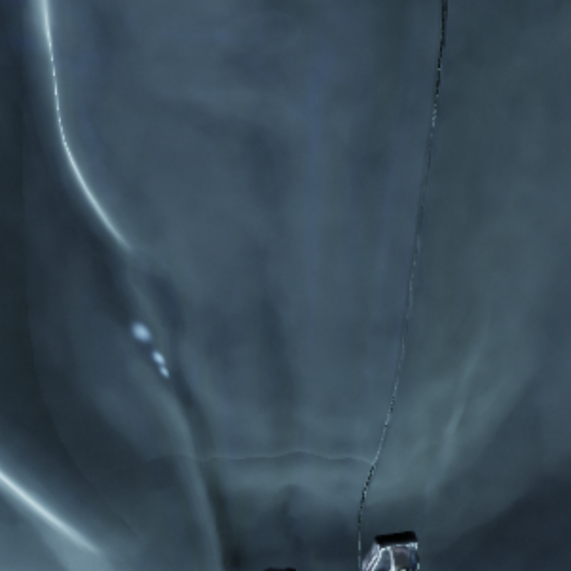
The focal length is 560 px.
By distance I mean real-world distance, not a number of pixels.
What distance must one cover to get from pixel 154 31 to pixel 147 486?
0.066 m

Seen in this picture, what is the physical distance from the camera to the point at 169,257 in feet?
0.209

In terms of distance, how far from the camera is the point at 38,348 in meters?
0.070

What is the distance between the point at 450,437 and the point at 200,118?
0.061 metres

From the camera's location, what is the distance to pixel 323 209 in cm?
5.6

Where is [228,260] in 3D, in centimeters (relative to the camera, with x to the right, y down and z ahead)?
(-0.6, -0.3, 6.2)

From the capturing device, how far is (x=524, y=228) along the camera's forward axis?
6.1 cm

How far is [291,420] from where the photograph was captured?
7.6cm

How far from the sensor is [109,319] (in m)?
0.070

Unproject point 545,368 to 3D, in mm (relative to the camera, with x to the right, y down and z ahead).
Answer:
(40, 14, 81)

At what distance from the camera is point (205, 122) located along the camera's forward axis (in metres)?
0.052

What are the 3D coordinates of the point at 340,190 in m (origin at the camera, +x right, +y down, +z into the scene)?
(0.005, -0.009, 0.054)

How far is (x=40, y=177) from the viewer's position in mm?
66

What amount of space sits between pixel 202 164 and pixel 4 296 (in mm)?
33

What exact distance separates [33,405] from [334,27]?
6.0 centimetres

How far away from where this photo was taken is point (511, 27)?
0.145ft

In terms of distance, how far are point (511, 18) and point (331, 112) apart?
0.019 m
